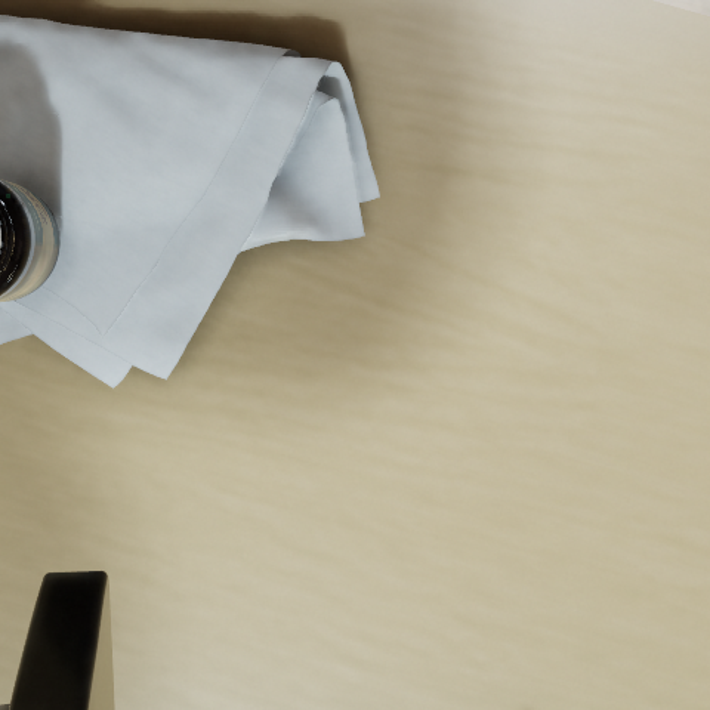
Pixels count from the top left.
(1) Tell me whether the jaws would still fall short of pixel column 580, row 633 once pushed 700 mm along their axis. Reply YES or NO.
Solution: NO
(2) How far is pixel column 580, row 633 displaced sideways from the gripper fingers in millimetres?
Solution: 115 mm right
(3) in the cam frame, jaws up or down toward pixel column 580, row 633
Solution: down
